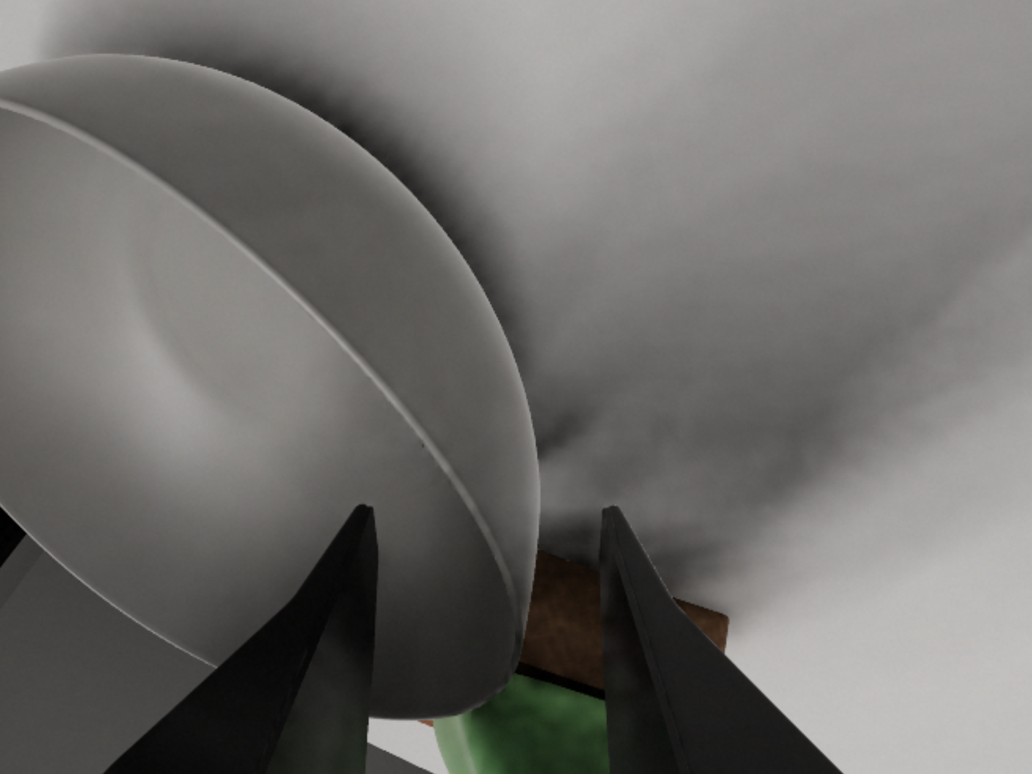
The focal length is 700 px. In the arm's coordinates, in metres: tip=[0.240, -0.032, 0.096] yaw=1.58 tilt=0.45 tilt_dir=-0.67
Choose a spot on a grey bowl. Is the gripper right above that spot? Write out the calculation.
Grey bowl: at (188, 366)
Spot straight below the gripper: (518, 457)
Gap right in the image ≈ -0.110 m
Gap up in the image ≈ -0.023 m, ignoring height (the point only appears above the landing spot because of the viewpoint)
Image right, in the arm's axes = (cos(yaw), sin(yaw)) = (cos(1.58), sin(1.58)) = (-0.009, 1.000)
Image up, in the arm's axes = (-sin(yaw), cos(yaw)) = (-1.000, -0.009)
Move = gap right · image right + gap up · image up = -0.110 · (-0.009, 1.000) + (-0.023) · (-1.000, -0.009) = (0.024, -0.110) m
Goal = tip + move = (0.240, -0.032) + (0.024, -0.110) = (0.264, -0.142) m
Distance to move = √(0.024² + (-0.110)²) = 0.113 m
Lined up (within 0.02 m)? 0.113 ≥ 0.02, so no
